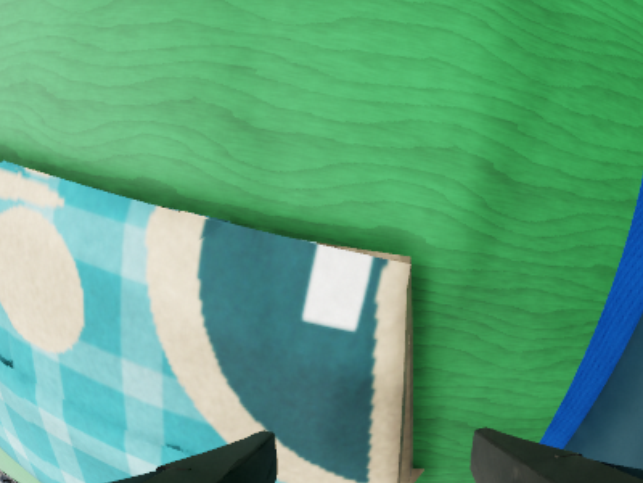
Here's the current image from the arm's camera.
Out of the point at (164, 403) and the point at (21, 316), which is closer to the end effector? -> the point at (164, 403)
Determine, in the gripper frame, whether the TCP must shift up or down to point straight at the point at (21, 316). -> up
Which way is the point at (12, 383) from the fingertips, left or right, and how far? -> left: 5.2 inches
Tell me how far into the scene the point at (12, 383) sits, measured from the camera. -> 3.4 inches
